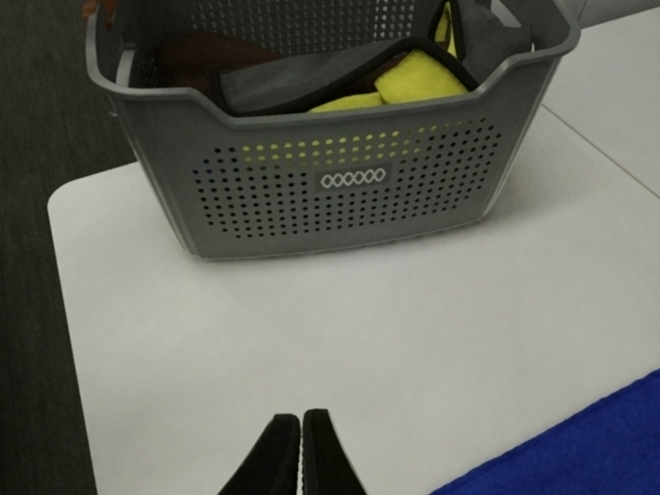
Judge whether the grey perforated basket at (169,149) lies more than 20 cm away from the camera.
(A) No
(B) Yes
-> (B)
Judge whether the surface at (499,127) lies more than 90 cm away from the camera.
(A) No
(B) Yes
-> (A)
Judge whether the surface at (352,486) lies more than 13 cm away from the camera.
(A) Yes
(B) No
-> (B)
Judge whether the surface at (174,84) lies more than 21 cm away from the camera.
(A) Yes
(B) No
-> (A)
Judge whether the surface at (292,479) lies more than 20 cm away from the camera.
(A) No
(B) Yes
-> (A)
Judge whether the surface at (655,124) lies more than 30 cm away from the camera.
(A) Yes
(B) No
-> (A)
